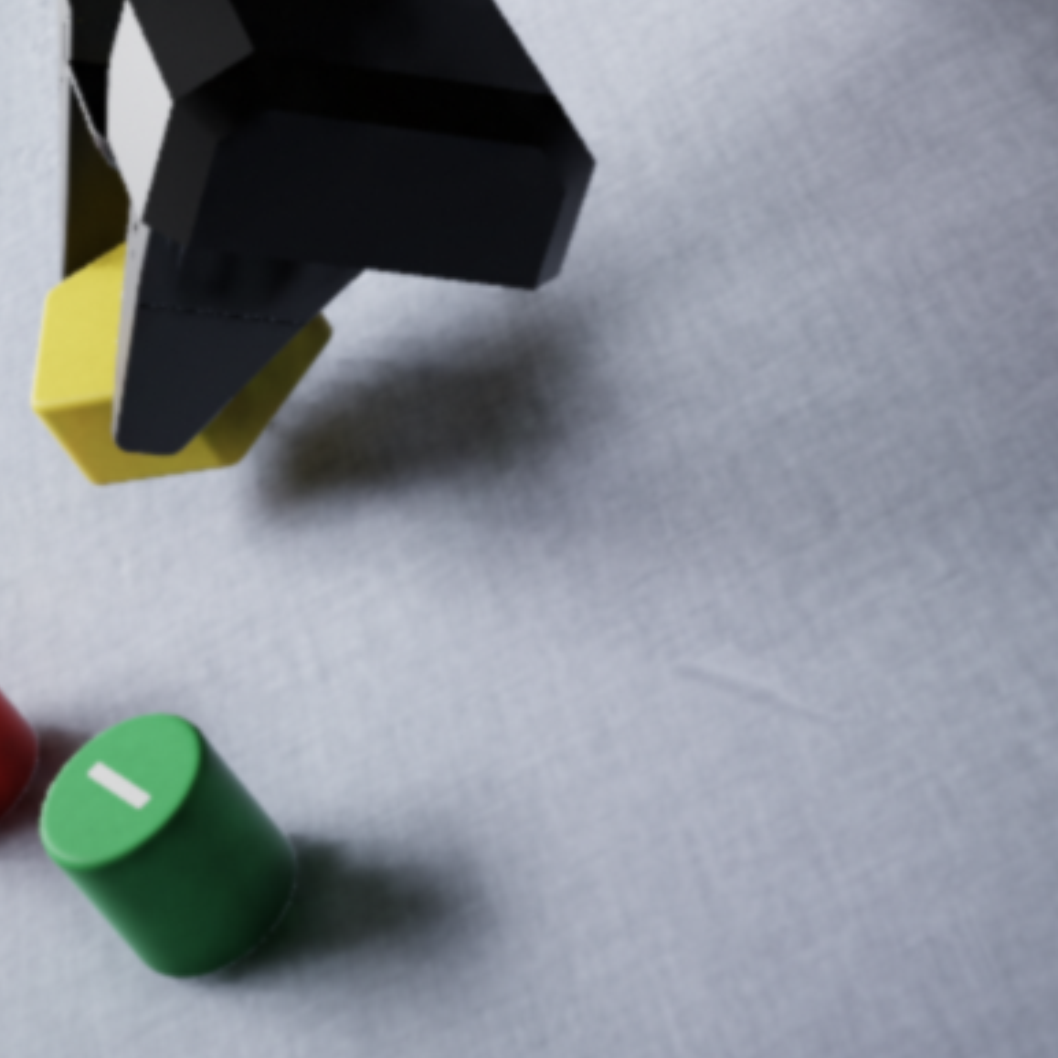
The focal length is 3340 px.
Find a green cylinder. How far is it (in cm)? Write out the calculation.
Location: (198, 862)
Endpoints: (84, 745), (255, 945)
Apparent size = sqrt((255 - 84)^2 + (945 - 745)^2) = 263 px
True size ≈ 3.9 cm
Depth = focal length * true size / apparent size = 3340 * 3.9 / 263 = 49.5 cm
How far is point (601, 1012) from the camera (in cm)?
45.5
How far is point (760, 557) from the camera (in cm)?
50.4
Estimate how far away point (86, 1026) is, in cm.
50.0
